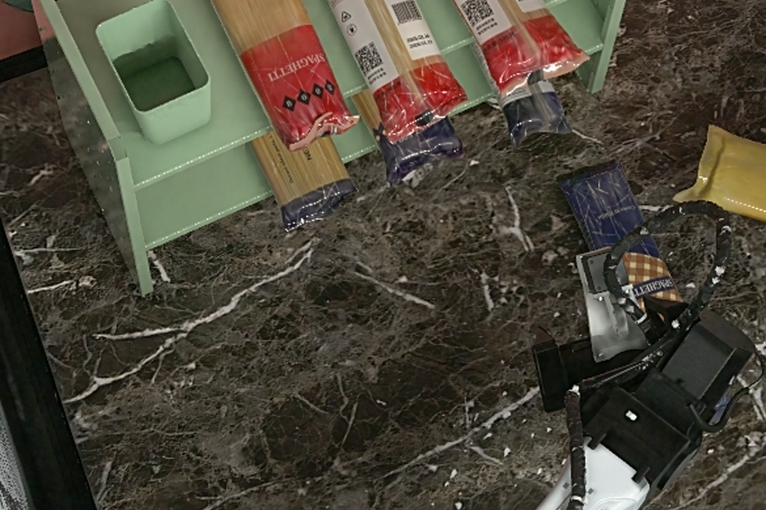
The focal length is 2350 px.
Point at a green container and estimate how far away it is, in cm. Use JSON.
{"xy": [132, 39], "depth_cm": 203.7}
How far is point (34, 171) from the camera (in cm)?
234.4
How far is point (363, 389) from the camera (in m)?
2.24
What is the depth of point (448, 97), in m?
2.04
